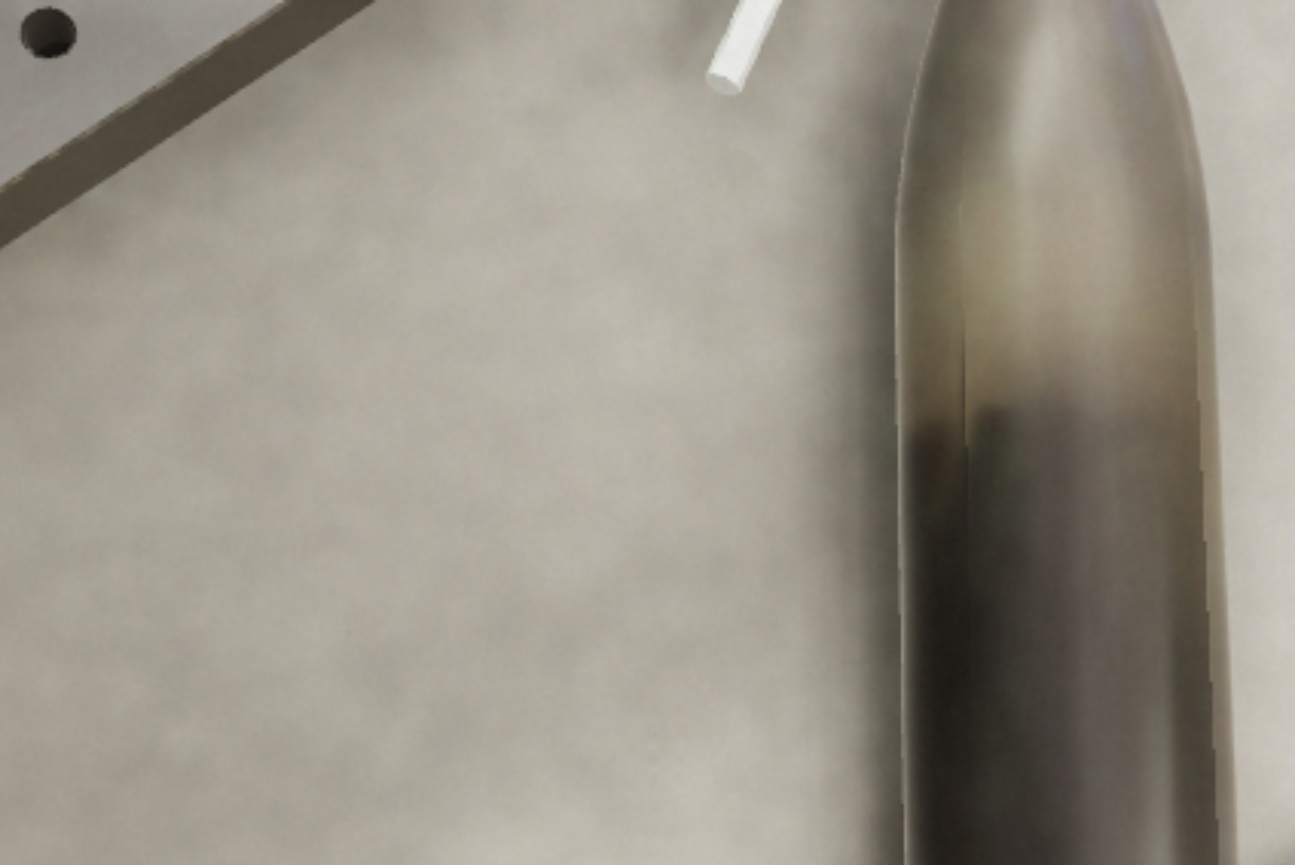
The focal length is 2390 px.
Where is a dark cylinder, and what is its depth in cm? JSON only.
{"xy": [1110, 591], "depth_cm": 27.0}
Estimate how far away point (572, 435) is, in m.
0.304
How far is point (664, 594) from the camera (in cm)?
30.3
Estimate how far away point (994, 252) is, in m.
0.278
